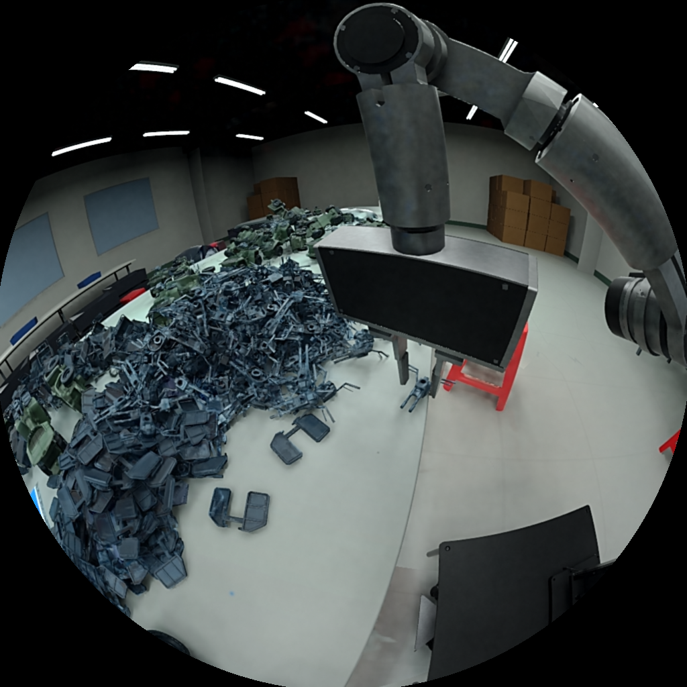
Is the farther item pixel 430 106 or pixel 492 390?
pixel 492 390

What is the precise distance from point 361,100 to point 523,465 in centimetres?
124.2

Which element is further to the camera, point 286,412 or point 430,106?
point 286,412

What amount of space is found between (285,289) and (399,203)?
0.32 meters

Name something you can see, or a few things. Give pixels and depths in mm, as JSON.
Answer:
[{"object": "green toy truck", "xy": [296, 237], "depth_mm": 921}, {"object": "loose panel", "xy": [259, 520], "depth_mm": 171}]

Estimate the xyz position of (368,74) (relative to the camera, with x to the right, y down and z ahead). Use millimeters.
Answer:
(13, -138, 66)

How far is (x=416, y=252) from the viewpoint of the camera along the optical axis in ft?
0.44

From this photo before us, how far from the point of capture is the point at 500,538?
0.35 m

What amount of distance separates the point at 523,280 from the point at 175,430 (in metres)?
0.34

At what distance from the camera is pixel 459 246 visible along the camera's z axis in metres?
0.14

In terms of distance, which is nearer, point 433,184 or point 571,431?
point 433,184

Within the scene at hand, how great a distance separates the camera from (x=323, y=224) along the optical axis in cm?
98.1

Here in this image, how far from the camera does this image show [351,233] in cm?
17.9

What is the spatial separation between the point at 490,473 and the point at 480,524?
234 millimetres

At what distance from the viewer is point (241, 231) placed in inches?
31.60

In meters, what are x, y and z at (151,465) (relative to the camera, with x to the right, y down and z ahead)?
(-0.198, 0.126, 0.169)

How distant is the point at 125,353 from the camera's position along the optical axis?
0.34 metres

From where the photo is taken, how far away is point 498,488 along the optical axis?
712 millimetres
